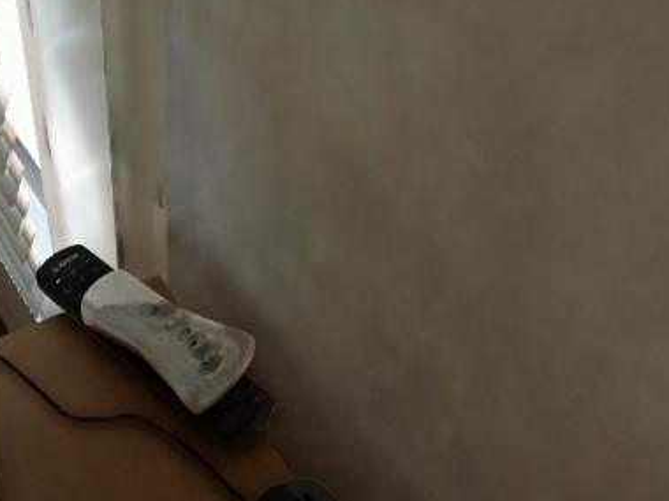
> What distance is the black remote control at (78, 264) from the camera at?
28.4 inches.
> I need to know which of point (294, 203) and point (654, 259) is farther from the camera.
Point (294, 203).
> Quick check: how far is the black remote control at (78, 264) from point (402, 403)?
11.5 inches.
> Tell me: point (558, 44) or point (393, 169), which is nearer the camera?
Point (558, 44).
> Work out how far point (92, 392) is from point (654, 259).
17.4 inches.
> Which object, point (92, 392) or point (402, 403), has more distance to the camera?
Point (92, 392).
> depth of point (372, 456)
25.3 inches.
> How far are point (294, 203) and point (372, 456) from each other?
7.3 inches.
